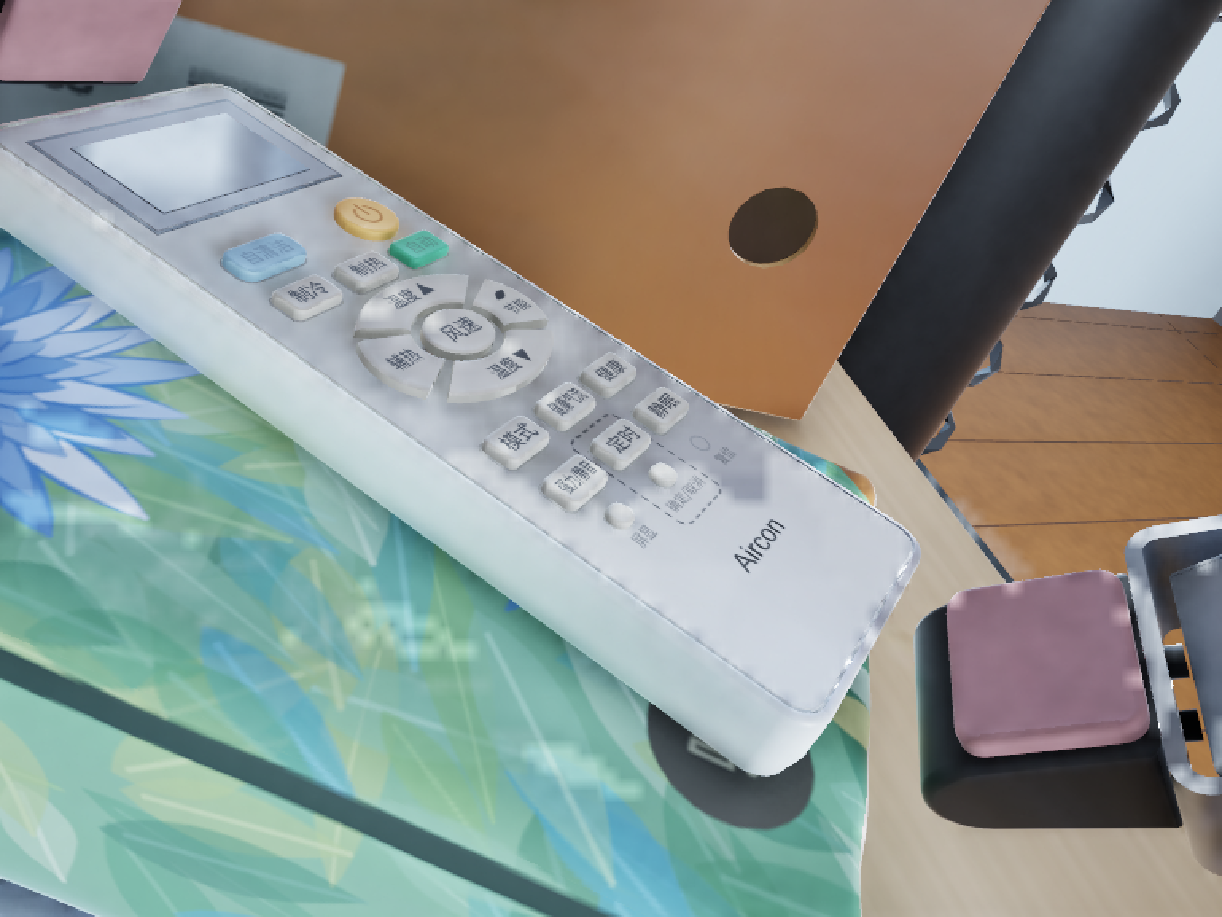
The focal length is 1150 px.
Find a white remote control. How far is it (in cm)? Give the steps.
Pixel: (148, 212)
Edge pixels: (28, 118), (858, 671)
Size in the image = √((858 − 28)² + (671 − 118)²) = 997 px
Actual size ≈ 13.4 cm
Depth = focal length × actual size / size in the image = 1150 × 13.4 / 997 = 15.5 cm
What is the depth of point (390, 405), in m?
0.141
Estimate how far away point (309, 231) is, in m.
0.164
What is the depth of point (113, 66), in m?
0.173
